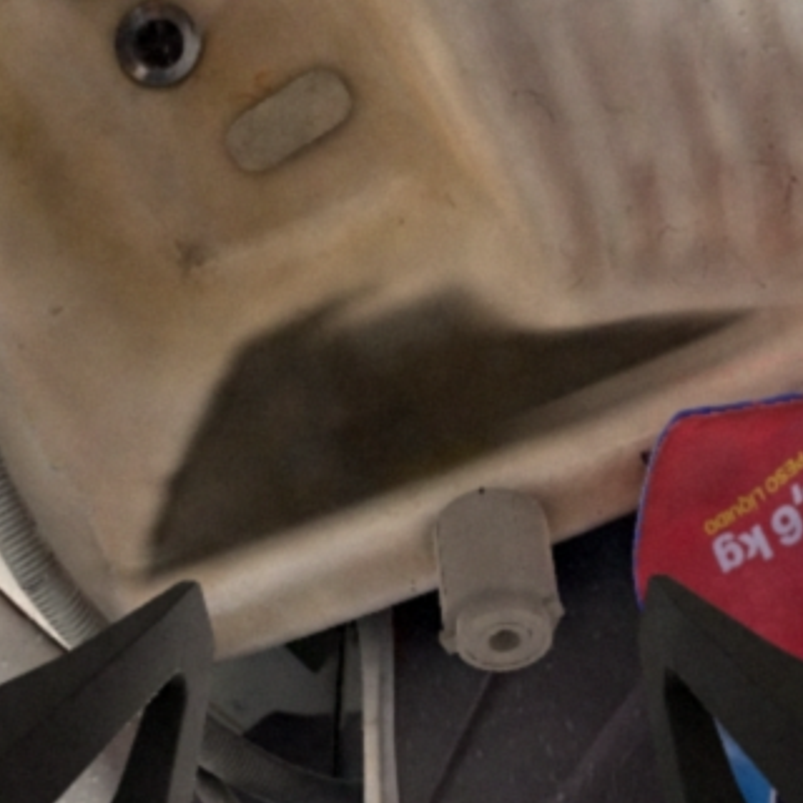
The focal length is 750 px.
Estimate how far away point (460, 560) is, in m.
0.273
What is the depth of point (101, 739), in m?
0.073
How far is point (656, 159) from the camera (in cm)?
30.6
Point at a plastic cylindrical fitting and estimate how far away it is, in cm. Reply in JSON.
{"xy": [510, 631], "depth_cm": 27.0}
